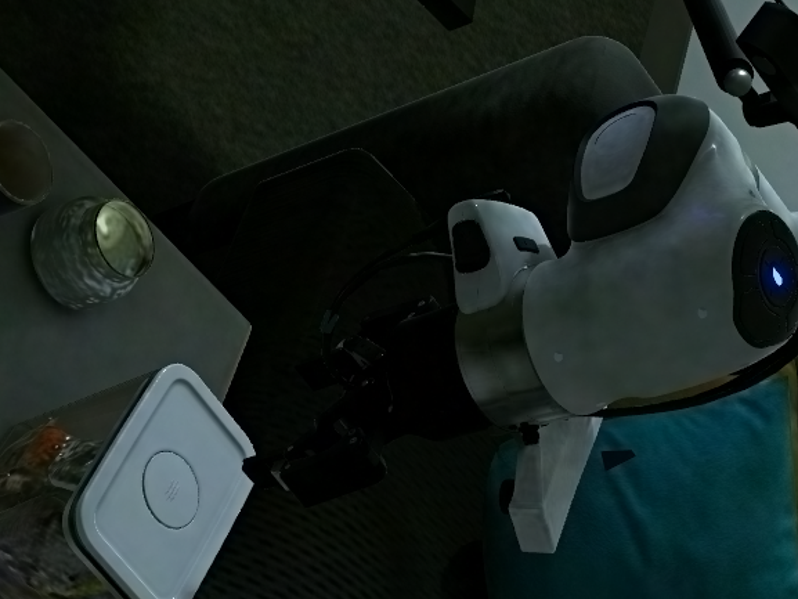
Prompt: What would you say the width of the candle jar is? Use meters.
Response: 0.09 m.

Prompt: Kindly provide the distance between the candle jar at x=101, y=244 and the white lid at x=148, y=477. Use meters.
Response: 0.25 m.

